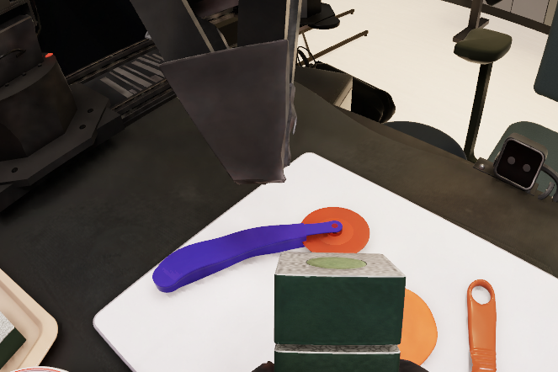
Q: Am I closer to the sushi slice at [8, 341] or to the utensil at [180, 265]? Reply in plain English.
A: The utensil is nearest.
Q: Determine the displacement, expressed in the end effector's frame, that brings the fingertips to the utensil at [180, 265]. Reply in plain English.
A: It's 112 mm to the left, 64 mm down and 171 mm forward.
